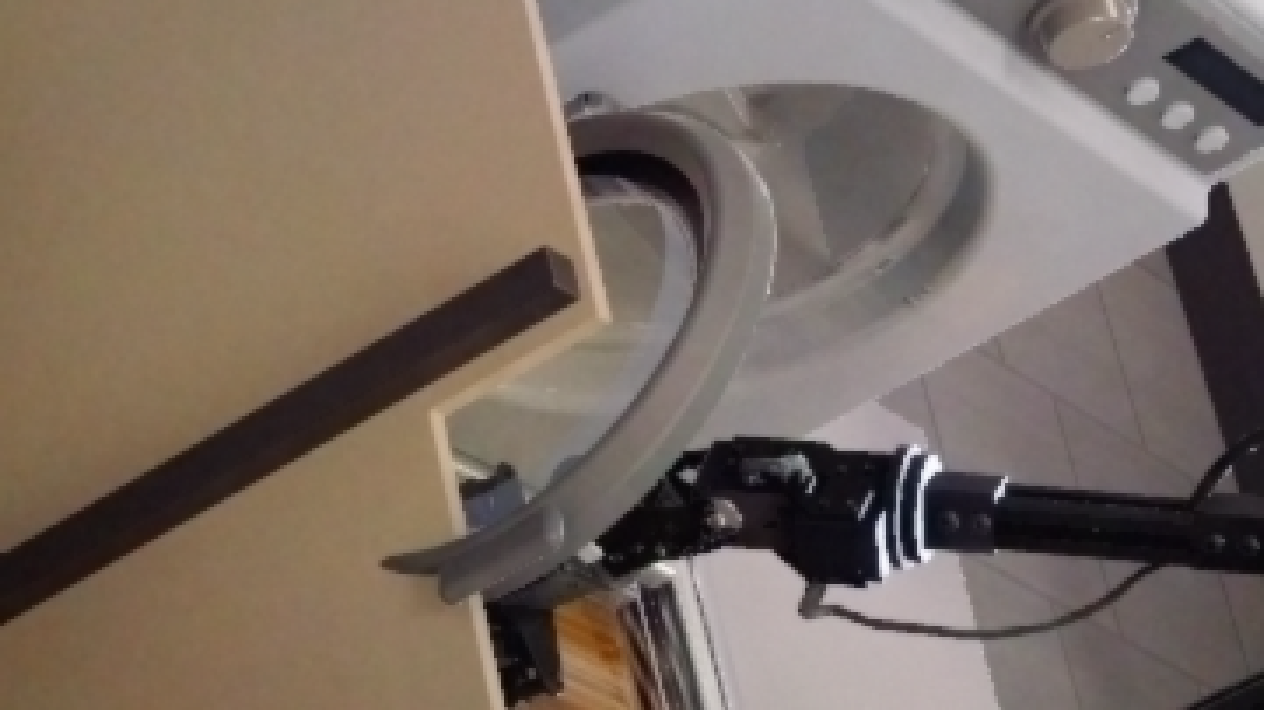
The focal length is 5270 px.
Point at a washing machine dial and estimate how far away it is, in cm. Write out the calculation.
Pixel: (1062, 15)
Edges: (1031, 41), (1137, 6)
Size in pixels = √((1137 − 1031)² + (41 − 6)²) = 112 px
Real size ≈ 4.9 cm
Distance = focal length × real size ÷ size in pixels = 5270 × 4.9 ÷ 112 = 230.6 cm
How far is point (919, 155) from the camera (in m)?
2.449
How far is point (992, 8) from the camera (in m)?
2.302
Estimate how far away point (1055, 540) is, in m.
2.125
